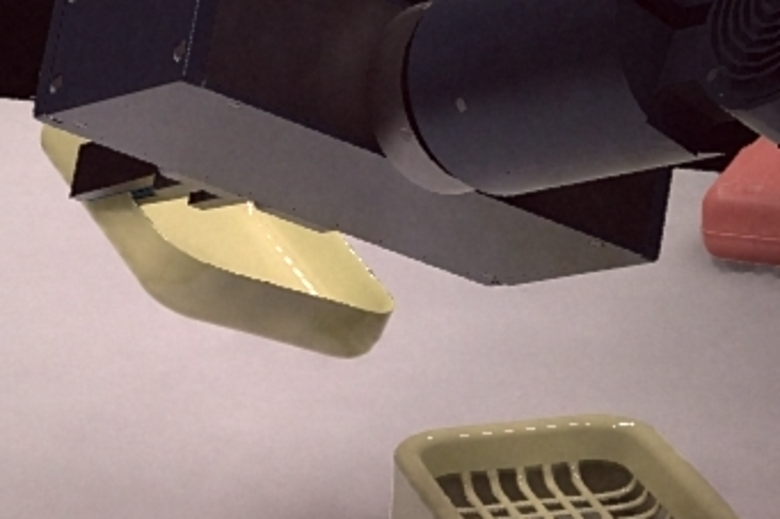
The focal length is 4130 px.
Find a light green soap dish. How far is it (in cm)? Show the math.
Pixel: (561, 451)
Opposite edges: (391, 494), (719, 494)
Apparent size = 719 − 391 = 328 px
Actual size ≈ 10.0 cm
Depth = focal length × actual size ÷ apparent size = 4130 × 10.0 ÷ 328 = 125.9 cm
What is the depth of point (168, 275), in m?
1.183
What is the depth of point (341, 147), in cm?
107.3
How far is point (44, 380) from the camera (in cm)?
140.7
